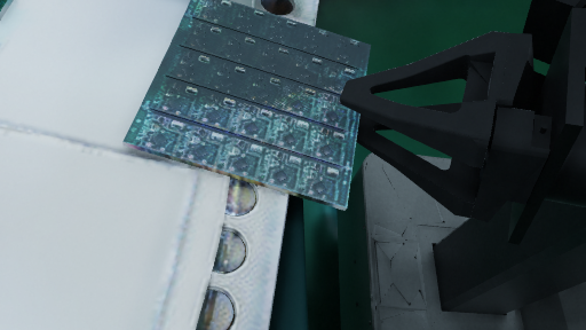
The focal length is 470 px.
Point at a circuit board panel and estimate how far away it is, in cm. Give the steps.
Position in the image: (278, 104)
Endpoints: (159, 67), (358, 126)
Apparent span = √((358 − 159)² + (126 − 67)²) = 208 px
Actual span ≈ 11.3 cm
Distance = focal length × actual span ÷ apparent span = 470 × 11.3 ÷ 208 = 25.5 cm
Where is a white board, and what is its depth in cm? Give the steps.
Position in the image: (252, 248)
Endpoints: (216, 254), (278, 268)
Apparent span = √((278 − 216)² + (268 − 254)²) = 64 px
Actual span ≈ 2.9 cm
Distance = focal length × actual span ÷ apparent span = 470 × 2.9 ÷ 64 = 21.3 cm
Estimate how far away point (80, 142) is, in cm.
22.6
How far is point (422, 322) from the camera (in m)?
0.78
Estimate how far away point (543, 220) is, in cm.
57.8
